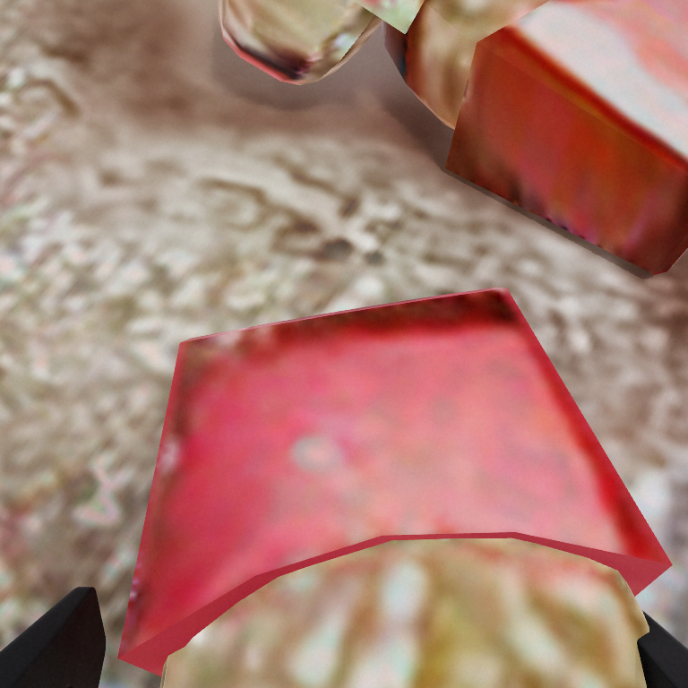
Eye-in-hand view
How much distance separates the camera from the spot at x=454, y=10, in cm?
Around 14.9cm
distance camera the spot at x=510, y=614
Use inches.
Around 4.0in
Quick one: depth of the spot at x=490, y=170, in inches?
Around 6.5in
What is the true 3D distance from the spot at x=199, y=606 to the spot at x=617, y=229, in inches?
Around 4.2in
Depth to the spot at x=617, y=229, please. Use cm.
Around 15.5cm
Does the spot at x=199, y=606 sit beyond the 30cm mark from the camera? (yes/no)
No
